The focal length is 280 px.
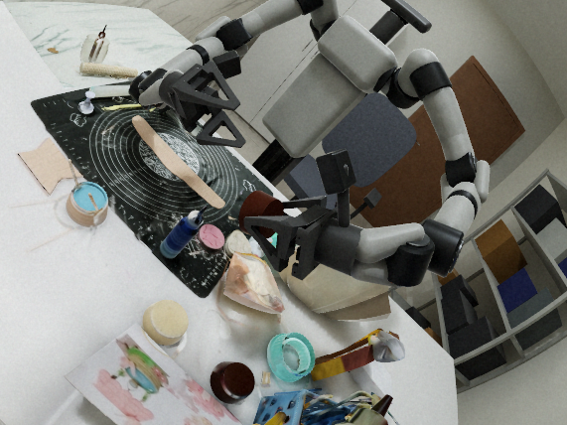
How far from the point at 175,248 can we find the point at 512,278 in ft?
6.636

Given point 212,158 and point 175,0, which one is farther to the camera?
point 175,0

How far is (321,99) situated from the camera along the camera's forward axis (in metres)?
0.716

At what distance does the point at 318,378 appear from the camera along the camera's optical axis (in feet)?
1.502

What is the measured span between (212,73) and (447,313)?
2.037m

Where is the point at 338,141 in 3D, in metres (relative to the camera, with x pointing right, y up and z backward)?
(0.358, 0.455, -1.774)

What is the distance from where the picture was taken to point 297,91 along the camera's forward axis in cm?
74.1

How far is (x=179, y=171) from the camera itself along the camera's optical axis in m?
0.557

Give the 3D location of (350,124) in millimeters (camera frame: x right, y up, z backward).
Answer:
(433, 557, -1726)

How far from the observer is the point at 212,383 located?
344 millimetres

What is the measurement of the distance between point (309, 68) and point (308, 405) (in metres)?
0.762

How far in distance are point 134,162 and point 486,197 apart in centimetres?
66.9

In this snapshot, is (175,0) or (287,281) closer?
(287,281)

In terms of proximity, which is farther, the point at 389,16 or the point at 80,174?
the point at 389,16

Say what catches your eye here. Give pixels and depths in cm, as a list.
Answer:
- yellow maroon box (384, 351): 39.0 cm
- dark brown round container (263, 203): 36.0 cm

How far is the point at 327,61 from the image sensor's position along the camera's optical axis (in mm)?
678

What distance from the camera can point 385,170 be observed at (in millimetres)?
1692

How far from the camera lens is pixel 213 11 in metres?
1.543
